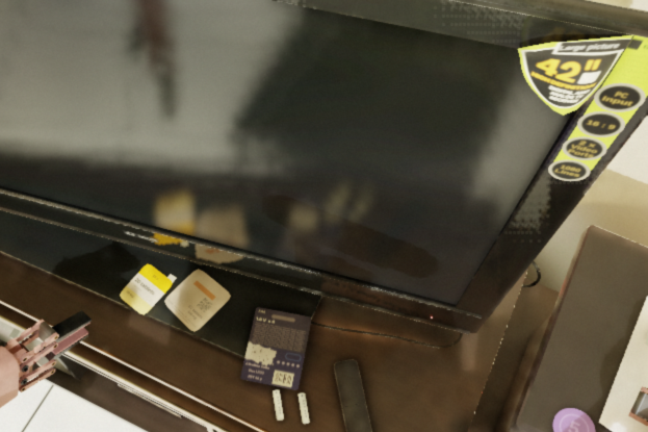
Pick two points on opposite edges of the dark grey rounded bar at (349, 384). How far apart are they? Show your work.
True size ~ 6.7 cm
Edges: (345, 360), (353, 404)
Apparent size = sqrt((353 - 345)**2 + (404 - 360)**2) = 45 px
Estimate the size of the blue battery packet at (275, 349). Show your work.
True size ~ 11.4 cm
Edges: (268, 385), (283, 312)
Apparent size = sqrt((283 - 268)**2 + (385 - 312)**2) = 75 px
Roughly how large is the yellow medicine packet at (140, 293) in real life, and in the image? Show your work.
True size ~ 7.0 cm
Edges: (130, 305), (160, 272)
Apparent size = sqrt((160 - 130)**2 + (305 - 272)**2) = 45 px
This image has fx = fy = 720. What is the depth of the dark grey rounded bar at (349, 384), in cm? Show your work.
Depth = focal length * true size / apparent size = 720 * 6.7 / 45 = 107.2 cm
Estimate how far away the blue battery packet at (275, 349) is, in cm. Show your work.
Depth = focal length * true size / apparent size = 720 * 11.4 / 75 = 109.4 cm
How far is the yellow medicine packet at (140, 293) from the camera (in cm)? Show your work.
Depth = focal length * true size / apparent size = 720 * 7.0 / 45 = 112.0 cm
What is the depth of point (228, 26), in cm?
60.9
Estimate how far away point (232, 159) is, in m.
0.811
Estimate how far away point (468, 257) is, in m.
0.850
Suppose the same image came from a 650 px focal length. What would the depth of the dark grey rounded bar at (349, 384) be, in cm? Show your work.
Depth = focal length * true size / apparent size = 650 * 6.7 / 45 = 96.8 cm
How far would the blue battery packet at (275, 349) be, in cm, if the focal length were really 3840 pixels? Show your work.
Depth = focal length * true size / apparent size = 3840 * 11.4 / 75 = 583.7 cm
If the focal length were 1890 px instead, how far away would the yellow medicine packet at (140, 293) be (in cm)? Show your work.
Depth = focal length * true size / apparent size = 1890 * 7.0 / 45 = 294.0 cm
